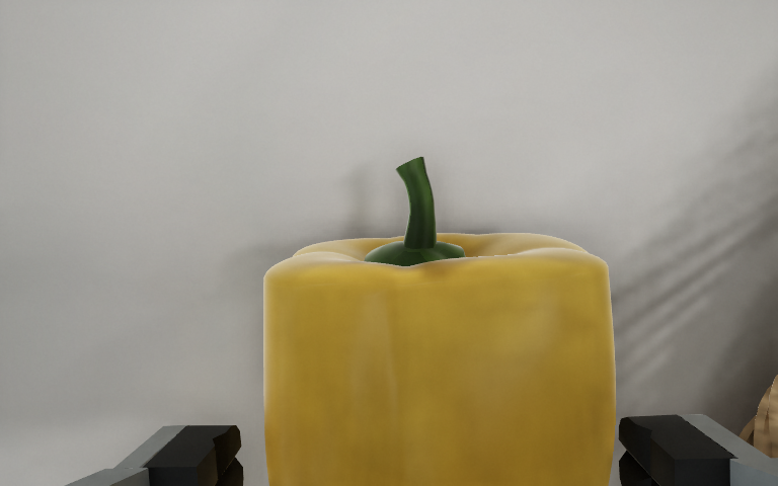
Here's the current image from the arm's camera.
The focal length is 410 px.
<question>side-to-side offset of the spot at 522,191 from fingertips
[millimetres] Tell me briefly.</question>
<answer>It comes to 27mm right.</answer>
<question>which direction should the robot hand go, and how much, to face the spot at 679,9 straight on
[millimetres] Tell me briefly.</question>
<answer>Approximately 68mm right and 104mm up.</answer>
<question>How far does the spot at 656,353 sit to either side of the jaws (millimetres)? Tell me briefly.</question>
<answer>Probably 66mm right.</answer>
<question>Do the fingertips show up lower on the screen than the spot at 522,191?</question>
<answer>Yes.</answer>
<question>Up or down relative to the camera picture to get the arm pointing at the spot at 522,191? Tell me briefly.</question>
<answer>Shift up.</answer>
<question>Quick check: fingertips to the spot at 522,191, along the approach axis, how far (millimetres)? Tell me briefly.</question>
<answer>29mm from the fingertips.</answer>
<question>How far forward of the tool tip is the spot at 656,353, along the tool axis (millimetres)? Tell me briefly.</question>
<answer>33mm.</answer>
